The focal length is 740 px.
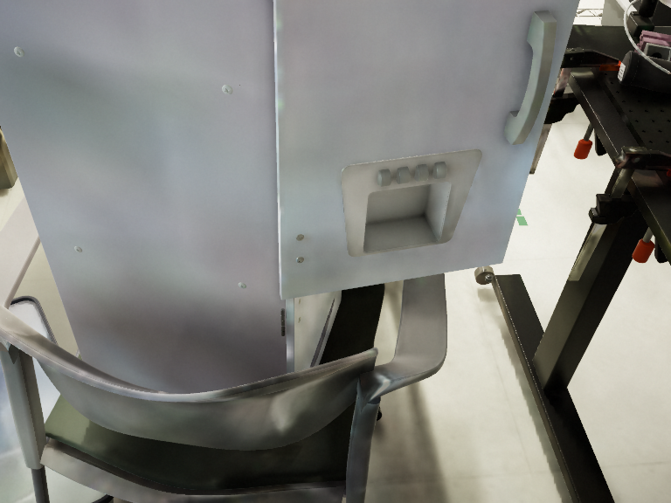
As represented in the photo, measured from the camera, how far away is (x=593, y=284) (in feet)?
4.309

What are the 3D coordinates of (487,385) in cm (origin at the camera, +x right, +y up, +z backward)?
(34.4, -30.2, -166.8)

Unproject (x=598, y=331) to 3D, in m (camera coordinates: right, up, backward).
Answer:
(0.638, -0.194, -1.797)

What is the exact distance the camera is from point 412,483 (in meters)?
1.490

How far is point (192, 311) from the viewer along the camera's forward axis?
0.855 metres

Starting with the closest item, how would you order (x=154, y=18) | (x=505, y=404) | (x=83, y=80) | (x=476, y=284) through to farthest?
(x=154, y=18) → (x=83, y=80) → (x=505, y=404) → (x=476, y=284)

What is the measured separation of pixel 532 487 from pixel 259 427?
32.66 inches

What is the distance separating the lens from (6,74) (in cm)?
67.2

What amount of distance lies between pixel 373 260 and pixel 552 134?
1.771 m

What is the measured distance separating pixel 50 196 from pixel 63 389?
0.274 m

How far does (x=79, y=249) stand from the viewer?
2.706 ft

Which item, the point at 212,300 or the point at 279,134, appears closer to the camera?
the point at 279,134

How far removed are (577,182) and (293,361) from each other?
1.573 meters

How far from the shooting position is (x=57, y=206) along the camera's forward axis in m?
0.784

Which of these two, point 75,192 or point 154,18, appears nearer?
point 154,18

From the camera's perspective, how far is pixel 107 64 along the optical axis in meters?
0.635

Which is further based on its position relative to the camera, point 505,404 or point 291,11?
point 505,404

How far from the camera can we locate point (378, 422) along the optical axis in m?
1.586

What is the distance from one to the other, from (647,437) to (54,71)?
1429 mm

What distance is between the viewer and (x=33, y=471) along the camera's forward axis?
3.522 ft

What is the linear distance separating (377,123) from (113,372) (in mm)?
561

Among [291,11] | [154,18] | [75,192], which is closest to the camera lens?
[291,11]

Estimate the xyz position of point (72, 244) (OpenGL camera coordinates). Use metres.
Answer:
(-0.293, 0.007, -0.824)
